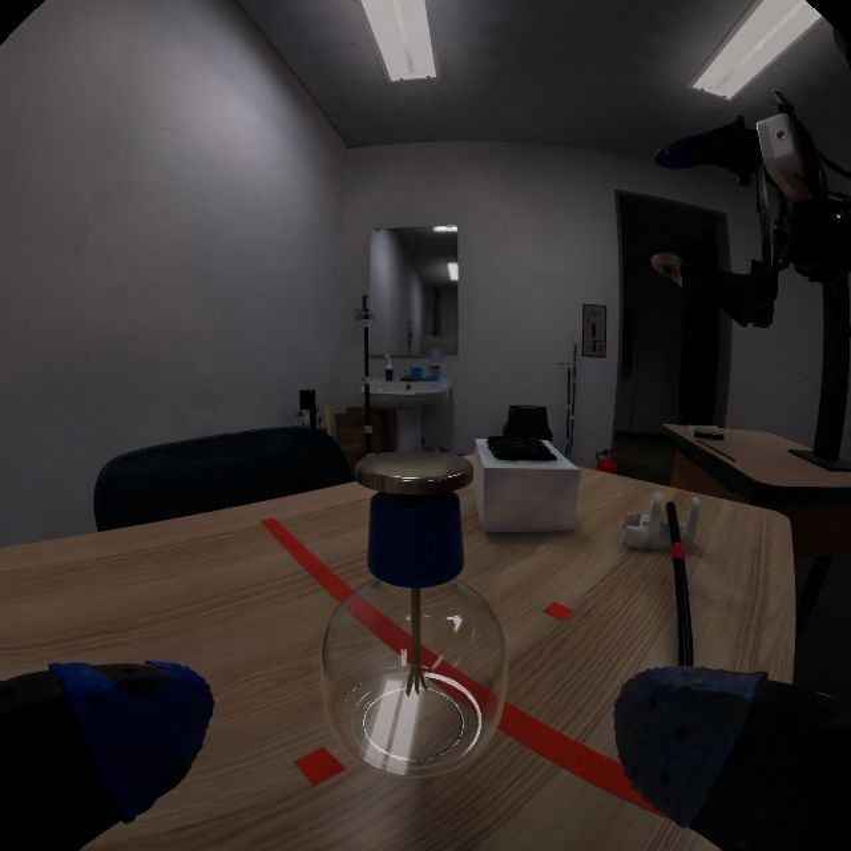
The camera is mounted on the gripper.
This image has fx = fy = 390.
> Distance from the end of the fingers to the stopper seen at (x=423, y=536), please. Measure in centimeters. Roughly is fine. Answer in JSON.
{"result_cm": 8}
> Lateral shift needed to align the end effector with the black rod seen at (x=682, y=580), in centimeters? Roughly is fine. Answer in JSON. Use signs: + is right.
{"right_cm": 22}
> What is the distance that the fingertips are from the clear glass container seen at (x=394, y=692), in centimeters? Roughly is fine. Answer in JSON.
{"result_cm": 8}
